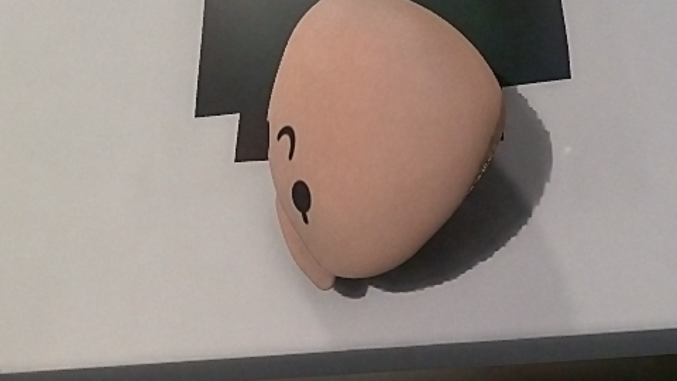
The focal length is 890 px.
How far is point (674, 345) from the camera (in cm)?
31.0
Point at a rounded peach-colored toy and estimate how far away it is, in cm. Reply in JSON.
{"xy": [374, 130], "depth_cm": 25.3}
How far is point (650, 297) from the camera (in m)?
0.30
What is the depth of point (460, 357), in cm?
31.2
